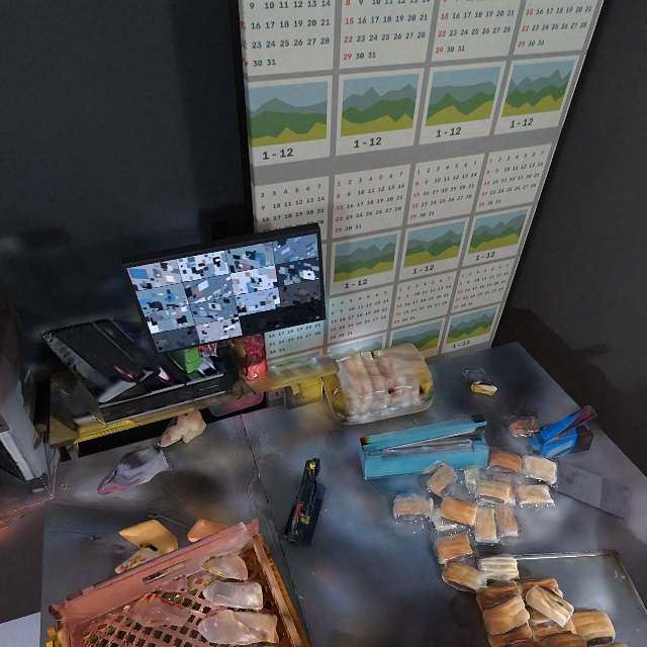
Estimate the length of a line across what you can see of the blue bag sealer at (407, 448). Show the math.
Actual size ≈ 43.1 cm
Edges: (359, 454), (486, 439)
Apparent size = √((486 − 359)² + (454 − 439)²) = 128 px
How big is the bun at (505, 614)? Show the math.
Actual size ≈ 11.3 cm
Edges: (485, 625), (524, 605)
Apparent size = √((524 − 485)² + (625 − 605)²) = 44 px
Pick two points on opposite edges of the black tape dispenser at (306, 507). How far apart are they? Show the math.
Actual size ≈ 22.6 cm
Edges: (296, 541), (320, 465)
Apparent size = √((320 − 296)² + (541 − 465)²) = 80 px
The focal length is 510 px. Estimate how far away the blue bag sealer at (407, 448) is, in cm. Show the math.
Distance from the camera = focal length × actual size / apparent size = 510 × 43.1 / 128 = 171.7 cm
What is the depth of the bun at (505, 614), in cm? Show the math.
Distance from the camera = focal length × actual size / apparent size = 510 × 11.3 / 44 = 131.0 cm
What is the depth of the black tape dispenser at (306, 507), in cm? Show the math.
Distance from the camera = focal length × actual size / apparent size = 510 × 22.6 / 80 = 144.1 cm
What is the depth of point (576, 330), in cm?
247.2
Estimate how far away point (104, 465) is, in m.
1.705
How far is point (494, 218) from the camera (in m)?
1.740
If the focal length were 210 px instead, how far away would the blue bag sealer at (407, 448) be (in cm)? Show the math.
Distance from the camera = focal length × actual size / apparent size = 210 × 43.1 / 128 = 70.7 cm
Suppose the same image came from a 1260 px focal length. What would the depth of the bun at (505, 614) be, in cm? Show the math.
Distance from the camera = focal length × actual size / apparent size = 1260 × 11.3 / 44 = 323.6 cm
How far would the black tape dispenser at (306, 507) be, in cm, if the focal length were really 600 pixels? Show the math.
Distance from the camera = focal length × actual size / apparent size = 600 × 22.6 / 80 = 169.5 cm
